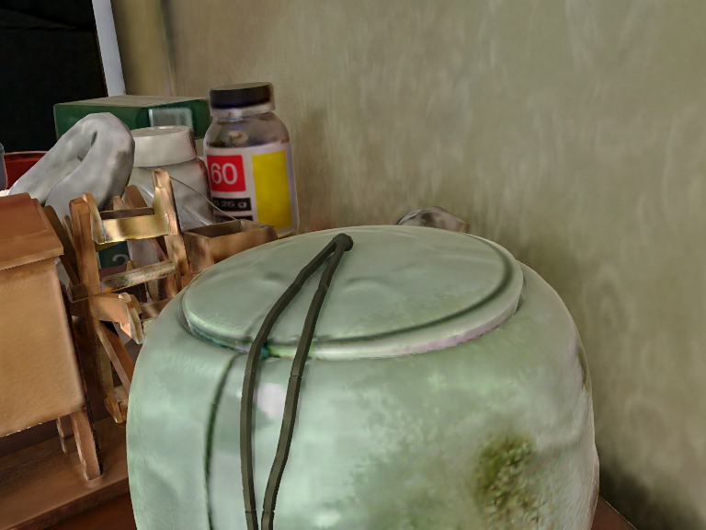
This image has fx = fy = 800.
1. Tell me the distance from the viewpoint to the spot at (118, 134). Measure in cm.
Along the camera's viewing axis, the spot at (118, 134) is 34.9cm out.
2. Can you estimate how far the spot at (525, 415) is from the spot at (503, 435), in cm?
The distance separating the spot at (503, 435) and the spot at (525, 415) is roughly 0.8cm.
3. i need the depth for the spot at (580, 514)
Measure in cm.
The range from the camera to the spot at (580, 514) is 20.7cm.
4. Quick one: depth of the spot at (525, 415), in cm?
As far as I can tell, the spot at (525, 415) is 18.5cm from the camera.
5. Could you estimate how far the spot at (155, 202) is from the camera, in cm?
The spot at (155, 202) appears at a camera distance of 30.4cm.
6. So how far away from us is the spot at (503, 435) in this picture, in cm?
The camera depth at the spot at (503, 435) is 18.1cm.
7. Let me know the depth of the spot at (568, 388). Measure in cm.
The spot at (568, 388) appears at a camera distance of 19.8cm.
